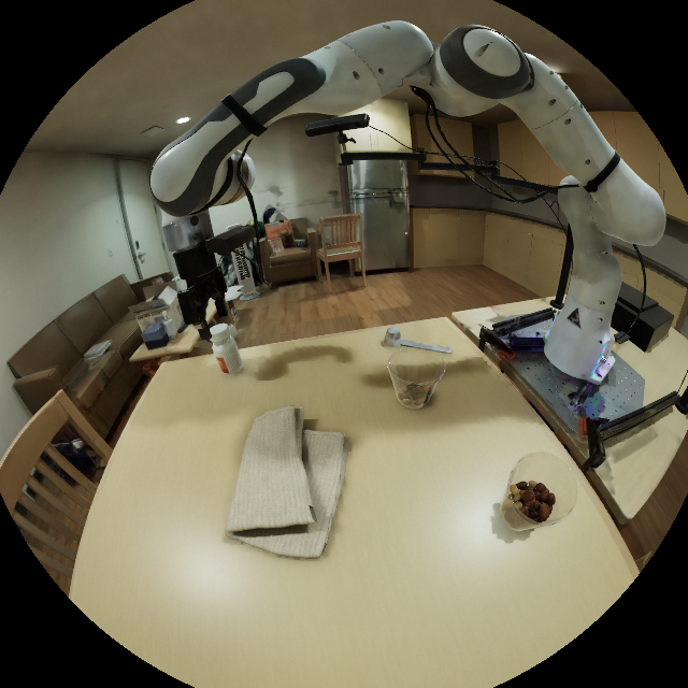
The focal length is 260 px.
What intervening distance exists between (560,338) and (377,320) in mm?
1883

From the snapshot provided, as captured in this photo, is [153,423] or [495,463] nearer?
[495,463]

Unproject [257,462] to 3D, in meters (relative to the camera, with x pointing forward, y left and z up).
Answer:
(0.287, 0.108, -0.148)

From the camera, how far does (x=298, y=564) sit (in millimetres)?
199

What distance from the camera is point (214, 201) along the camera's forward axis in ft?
0.891

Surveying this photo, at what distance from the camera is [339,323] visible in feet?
7.504

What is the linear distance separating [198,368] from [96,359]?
1.724m

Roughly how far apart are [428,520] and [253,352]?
1.576 ft

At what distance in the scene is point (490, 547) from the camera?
0.185 metres

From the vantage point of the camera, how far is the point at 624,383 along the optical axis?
34.4 centimetres

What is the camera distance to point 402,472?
29.1 cm

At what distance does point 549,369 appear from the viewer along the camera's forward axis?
1.436 ft

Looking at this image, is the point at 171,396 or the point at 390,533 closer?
the point at 390,533

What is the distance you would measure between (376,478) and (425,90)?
0.540 meters

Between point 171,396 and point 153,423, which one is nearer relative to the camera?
point 153,423

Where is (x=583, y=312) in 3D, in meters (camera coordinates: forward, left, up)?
(0.327, -0.438, 0.058)

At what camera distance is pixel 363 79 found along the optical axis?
0.189m
